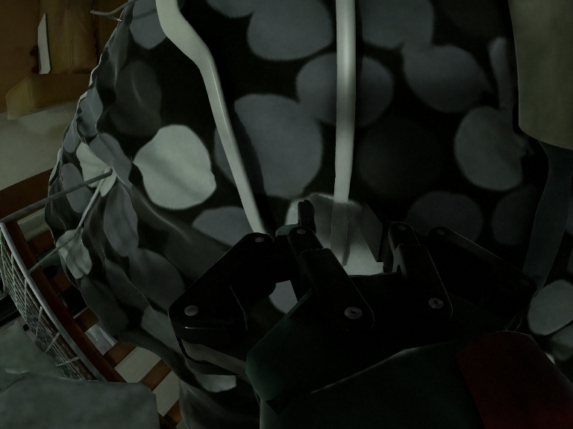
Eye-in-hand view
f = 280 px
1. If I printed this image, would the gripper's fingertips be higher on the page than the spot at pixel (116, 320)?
yes
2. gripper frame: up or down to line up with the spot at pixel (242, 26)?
up
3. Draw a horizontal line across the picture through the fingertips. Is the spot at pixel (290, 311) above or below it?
below
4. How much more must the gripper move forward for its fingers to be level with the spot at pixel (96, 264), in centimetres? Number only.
17.3
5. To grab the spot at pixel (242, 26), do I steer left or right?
left
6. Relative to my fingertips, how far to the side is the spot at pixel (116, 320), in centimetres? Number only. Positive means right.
-29.6
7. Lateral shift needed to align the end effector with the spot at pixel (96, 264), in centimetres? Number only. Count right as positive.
-33.9
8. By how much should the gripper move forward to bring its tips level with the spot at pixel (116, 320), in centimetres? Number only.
11.7
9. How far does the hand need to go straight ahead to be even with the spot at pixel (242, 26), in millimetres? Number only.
45
